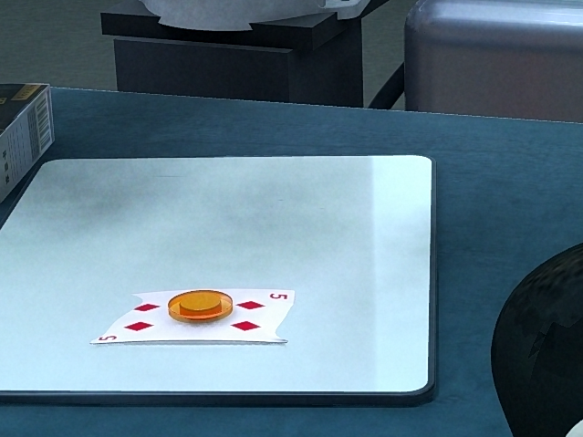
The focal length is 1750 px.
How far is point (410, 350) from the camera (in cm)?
74.6
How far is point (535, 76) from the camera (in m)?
1.20
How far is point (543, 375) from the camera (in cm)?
48.6
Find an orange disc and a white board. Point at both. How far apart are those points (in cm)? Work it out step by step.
Orange disc: at (213, 306), depth ≈ 77.9 cm
White board: at (19, 297), depth ≈ 82.0 cm
Difference across the image ≈ 9.2 cm
Depth difference = 82.0 − 77.9 = 4.1 cm
Total distance = √(difference across the image² + depth difference²) = √(9.2² + 4.1²) = 10.1 cm
